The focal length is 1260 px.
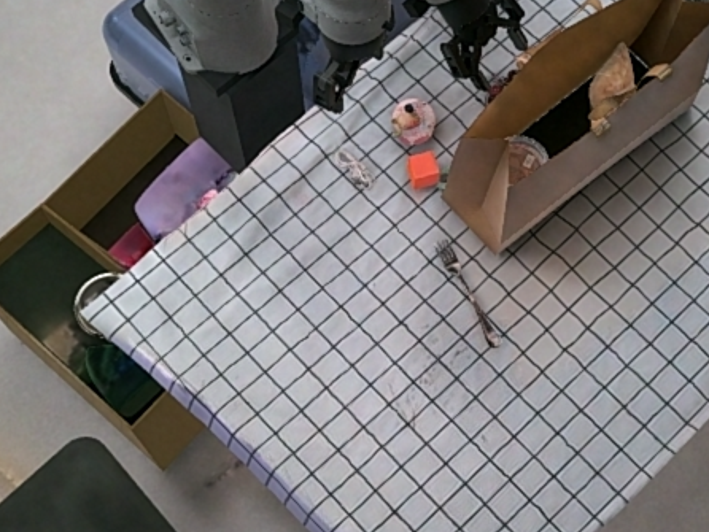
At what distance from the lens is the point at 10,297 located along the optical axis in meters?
2.287

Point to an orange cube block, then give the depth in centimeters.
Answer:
(422, 169), 186.4 centimeters

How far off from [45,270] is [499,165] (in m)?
0.985

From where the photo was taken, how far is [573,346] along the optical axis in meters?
1.797

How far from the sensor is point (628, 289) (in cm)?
182.7

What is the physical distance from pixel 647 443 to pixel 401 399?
0.348 meters

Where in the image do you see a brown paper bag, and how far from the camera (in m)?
(682, 61), 1.707 m

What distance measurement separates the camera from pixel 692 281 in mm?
1829

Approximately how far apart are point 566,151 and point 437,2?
316 mm

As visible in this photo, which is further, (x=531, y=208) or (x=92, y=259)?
(x=92, y=259)

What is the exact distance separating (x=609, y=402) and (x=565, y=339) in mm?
110

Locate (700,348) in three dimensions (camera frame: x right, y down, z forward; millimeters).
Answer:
(495, 119, 1791)

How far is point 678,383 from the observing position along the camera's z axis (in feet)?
5.817

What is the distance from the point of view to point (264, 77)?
1996 mm

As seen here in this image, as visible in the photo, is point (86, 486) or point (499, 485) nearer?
point (499, 485)

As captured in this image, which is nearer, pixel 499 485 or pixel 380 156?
pixel 499 485

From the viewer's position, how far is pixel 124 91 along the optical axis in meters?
2.568

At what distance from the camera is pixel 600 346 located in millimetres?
1796

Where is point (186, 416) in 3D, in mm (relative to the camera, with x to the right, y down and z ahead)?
(-306, 276, 2336)
